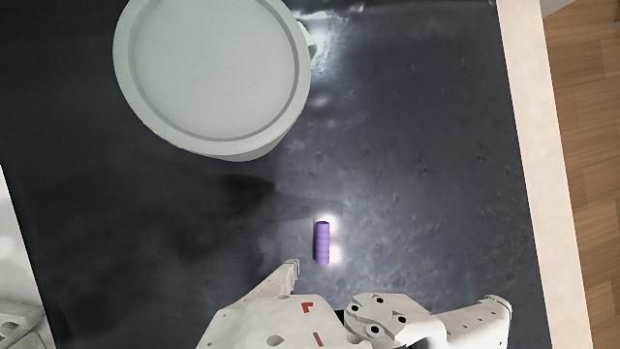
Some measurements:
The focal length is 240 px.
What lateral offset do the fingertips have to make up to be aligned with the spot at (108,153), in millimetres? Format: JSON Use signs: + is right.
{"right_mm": -162}
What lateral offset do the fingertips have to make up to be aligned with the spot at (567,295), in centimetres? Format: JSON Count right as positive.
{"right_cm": 29.9}
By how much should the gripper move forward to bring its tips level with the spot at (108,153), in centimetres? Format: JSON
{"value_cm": 3.7}
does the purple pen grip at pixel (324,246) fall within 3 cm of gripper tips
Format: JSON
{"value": false}
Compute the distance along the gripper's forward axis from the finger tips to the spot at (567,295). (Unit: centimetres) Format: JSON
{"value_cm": 12.0}
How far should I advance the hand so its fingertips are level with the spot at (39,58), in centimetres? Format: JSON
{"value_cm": 3.5}
